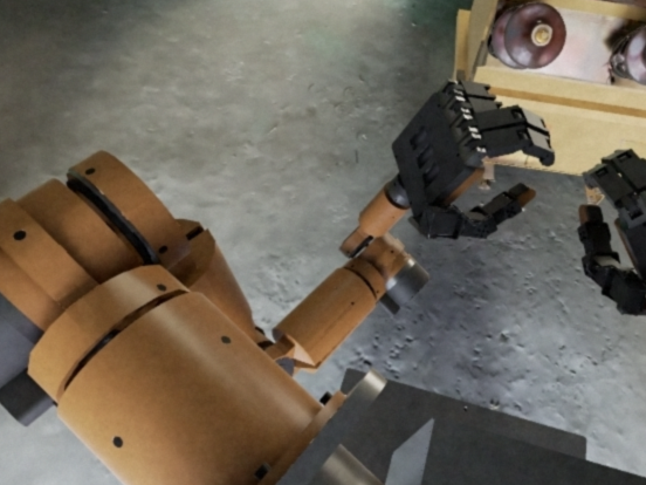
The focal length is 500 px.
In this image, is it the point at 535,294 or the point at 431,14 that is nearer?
the point at 535,294

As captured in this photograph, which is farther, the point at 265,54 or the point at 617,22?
the point at 265,54

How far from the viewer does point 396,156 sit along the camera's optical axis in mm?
695

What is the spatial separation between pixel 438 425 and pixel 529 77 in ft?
4.32

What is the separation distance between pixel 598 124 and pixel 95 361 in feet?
5.17

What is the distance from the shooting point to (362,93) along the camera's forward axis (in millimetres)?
1985

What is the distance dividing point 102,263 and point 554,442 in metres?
0.96

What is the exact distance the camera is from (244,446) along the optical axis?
1.201ft

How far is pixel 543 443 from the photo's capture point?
39.43 inches

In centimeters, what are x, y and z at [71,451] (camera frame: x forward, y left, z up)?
(143.8, 61.4, -52.1)

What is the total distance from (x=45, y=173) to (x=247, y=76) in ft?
2.53

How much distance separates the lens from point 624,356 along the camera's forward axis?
1.47 m

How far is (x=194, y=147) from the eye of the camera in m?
1.87

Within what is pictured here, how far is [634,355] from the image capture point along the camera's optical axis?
1.47 metres

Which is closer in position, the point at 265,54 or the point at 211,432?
the point at 211,432

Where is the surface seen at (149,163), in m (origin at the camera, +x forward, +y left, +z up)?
(1.837, 0.576, 0.284)

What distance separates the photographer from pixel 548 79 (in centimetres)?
134.5
